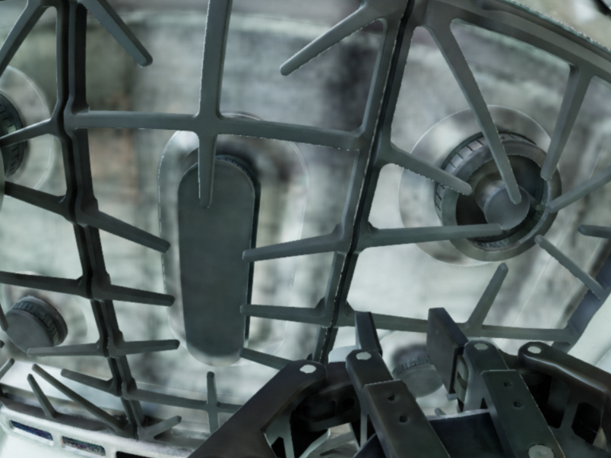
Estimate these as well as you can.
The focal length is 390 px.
Am I, at my fingertips, closer than 44 centimetres to point <387, 280>?
Options: Yes | No
Yes
In the wrist image, what vertical offset does point <150, 147> have from the end effector's pointing axis?
Options: down: 9.0 centimetres | up: 9.0 centimetres
up: 9.0 centimetres
Would moving the gripper 7.3 centimetres in its pointing direction leave it still before point <150, 147>?
Options: No | Yes
Yes
How do I reposition the tool tip sideways and up or down so it's aimed at point <106, 86>?
Options: right: 21.2 centimetres, then down: 14.7 centimetres | right: 21.2 centimetres, then up: 14.7 centimetres | left: 21.2 centimetres, then up: 14.7 centimetres | left: 21.2 centimetres, then down: 14.7 centimetres
left: 21.2 centimetres, then up: 14.7 centimetres
State whether point <150, 147> appears left or right of the gripper.
Options: left | right
left
Distance from the jaw tips to point <106, 86> along the approach axis?
Options: 32.1 centimetres | 15.0 centimetres | 7.0 centimetres
15.0 centimetres
